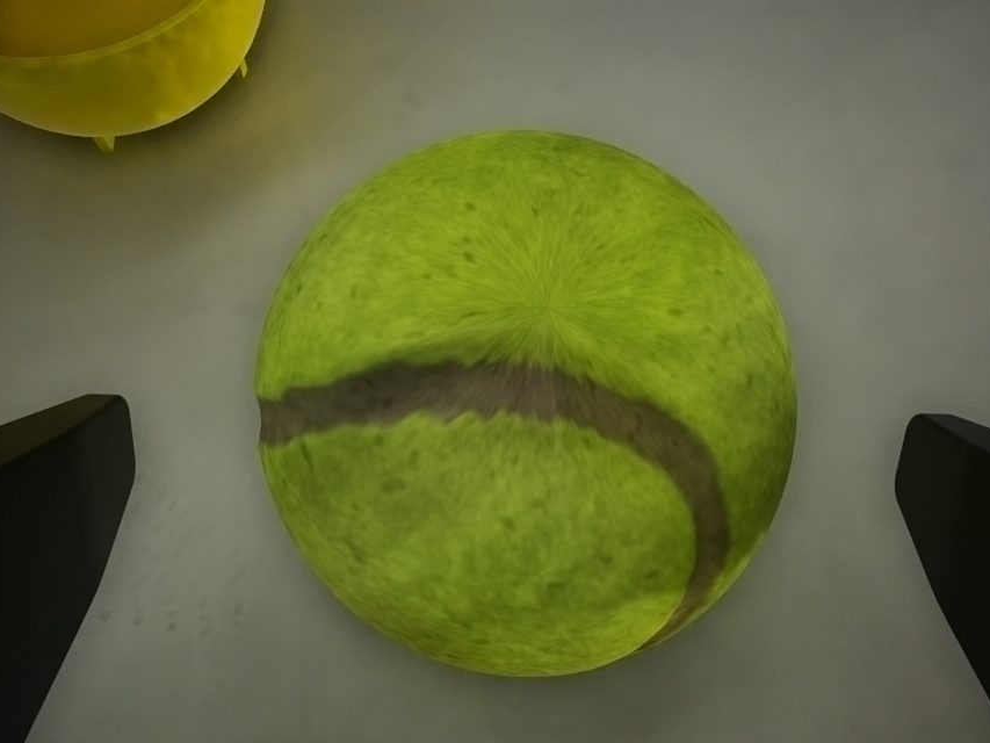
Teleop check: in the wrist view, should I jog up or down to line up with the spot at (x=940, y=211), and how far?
12 mm up.
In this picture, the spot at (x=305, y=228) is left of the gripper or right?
left
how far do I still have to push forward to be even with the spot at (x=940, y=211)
Looks like 60 mm.
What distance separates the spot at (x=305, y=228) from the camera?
The camera is 160 mm from the spot at (x=305, y=228).
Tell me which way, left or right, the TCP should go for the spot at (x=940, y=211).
Going by the photo, right.
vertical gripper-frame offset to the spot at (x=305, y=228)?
11 mm up relative to the gripper axis.
